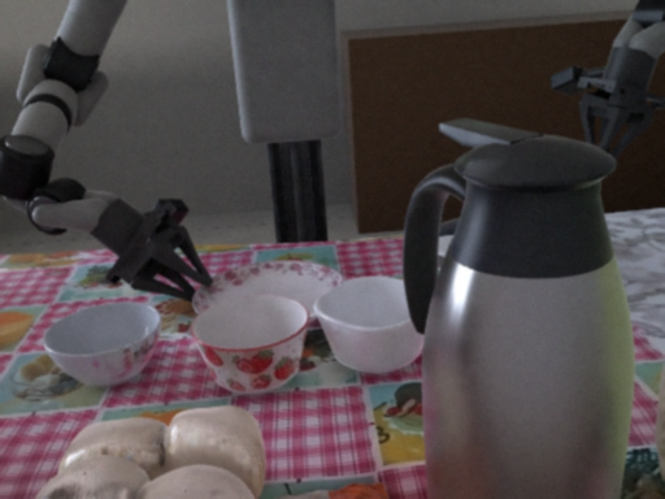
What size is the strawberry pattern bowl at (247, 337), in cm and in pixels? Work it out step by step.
True size ~ 9.9 cm
Edge pixels: (196, 345), (303, 345)
Size in pixels = 303 - 196 = 107 px
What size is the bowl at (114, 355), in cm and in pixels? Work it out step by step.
True size ~ 10.3 cm
Edge pixels: (53, 360), (160, 329)
Size in pixels = sqrt((160 - 53)**2 + (360 - 329)**2) = 111 px
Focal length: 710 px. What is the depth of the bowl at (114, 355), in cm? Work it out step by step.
Distance from the camera = focal length * true size / size in pixels = 710 * 10.3 / 111 = 65.9 cm
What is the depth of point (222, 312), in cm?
72.3
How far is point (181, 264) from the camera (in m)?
0.81
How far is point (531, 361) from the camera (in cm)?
38.1
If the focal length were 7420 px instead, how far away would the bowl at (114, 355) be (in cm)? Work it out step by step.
Distance from the camera = focal length * true size / size in pixels = 7420 * 10.3 / 111 = 688.5 cm
